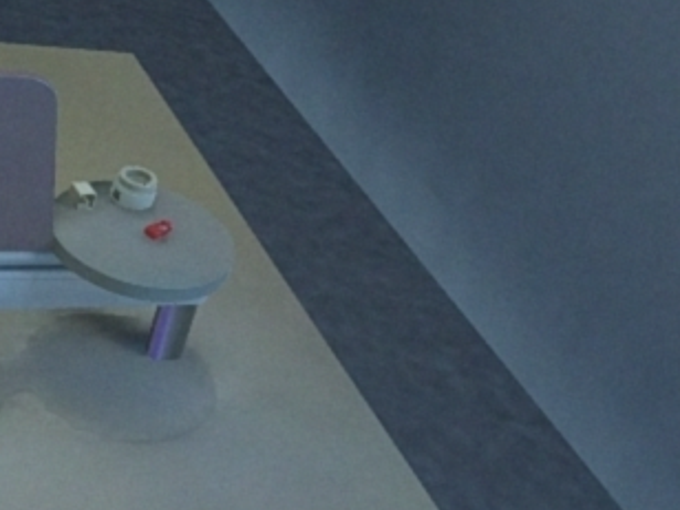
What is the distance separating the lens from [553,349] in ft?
9.251

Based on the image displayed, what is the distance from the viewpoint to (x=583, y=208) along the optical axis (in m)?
2.732

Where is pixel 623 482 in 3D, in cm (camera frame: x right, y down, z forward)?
(57.5, 46.0, 264.2)

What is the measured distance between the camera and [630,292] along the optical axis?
262.0 centimetres

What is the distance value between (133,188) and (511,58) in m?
1.818

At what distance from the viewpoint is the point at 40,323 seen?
132.3cm

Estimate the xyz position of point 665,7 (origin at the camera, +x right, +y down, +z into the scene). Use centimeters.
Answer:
(64.1, -48.8, 252.8)

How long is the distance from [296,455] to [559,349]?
1609 mm

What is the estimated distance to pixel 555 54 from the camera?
280.3 centimetres

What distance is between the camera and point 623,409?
264.0 centimetres

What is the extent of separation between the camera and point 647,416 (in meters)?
2.583

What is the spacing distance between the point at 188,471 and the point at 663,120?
1609 mm

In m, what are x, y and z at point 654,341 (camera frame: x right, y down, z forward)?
(0.621, 0.169, 2.565)

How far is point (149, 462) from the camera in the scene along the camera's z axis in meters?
1.203

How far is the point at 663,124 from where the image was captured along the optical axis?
8.324 feet
